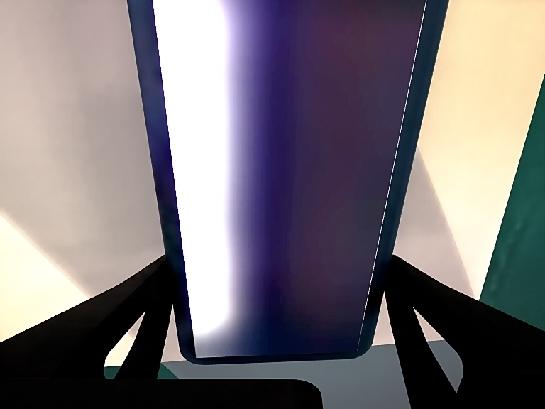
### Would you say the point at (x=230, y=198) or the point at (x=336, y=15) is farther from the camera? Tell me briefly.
The point at (x=230, y=198) sits farther back.

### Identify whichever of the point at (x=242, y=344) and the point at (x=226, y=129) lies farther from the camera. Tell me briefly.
the point at (x=242, y=344)

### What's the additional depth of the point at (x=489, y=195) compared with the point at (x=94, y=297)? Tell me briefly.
I'd say 7 centimetres.

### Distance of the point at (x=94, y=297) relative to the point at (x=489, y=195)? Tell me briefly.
Close to 17 centimetres.

